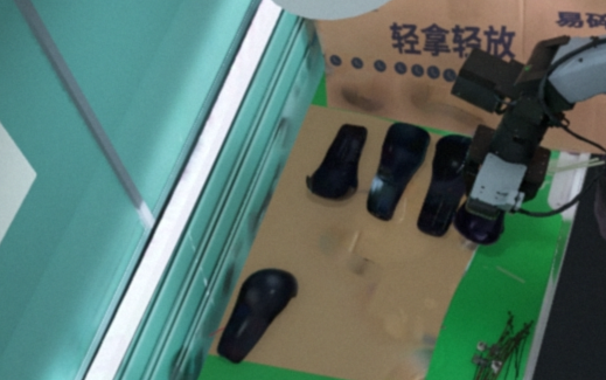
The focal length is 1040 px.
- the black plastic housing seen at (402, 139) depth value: 1.52 m
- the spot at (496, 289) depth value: 1.40 m
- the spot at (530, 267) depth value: 1.41 m
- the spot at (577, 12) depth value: 1.31 m
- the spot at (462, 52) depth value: 1.41 m
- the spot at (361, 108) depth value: 1.57 m
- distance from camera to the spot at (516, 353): 1.34 m
